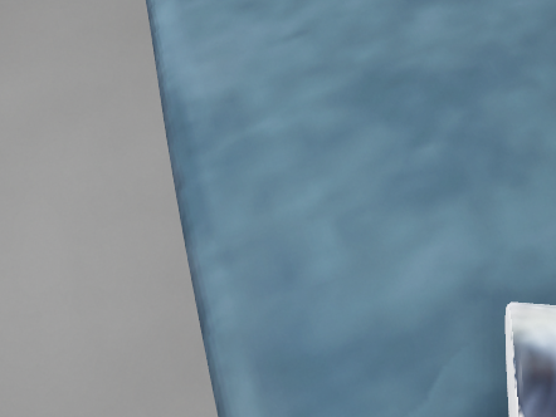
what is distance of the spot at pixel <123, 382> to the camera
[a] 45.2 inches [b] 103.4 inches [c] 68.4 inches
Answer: a
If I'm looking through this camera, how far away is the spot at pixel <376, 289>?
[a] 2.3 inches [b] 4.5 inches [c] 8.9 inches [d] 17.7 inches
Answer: c
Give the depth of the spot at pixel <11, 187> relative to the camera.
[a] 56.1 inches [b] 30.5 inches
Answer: a
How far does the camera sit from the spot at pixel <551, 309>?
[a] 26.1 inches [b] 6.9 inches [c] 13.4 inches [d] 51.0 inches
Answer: b
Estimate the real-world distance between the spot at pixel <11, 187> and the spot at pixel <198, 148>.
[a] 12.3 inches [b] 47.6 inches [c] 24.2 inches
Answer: b
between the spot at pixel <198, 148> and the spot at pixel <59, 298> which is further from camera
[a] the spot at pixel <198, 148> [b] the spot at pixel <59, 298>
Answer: b
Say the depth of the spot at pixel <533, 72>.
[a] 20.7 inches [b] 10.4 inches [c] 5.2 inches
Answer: b
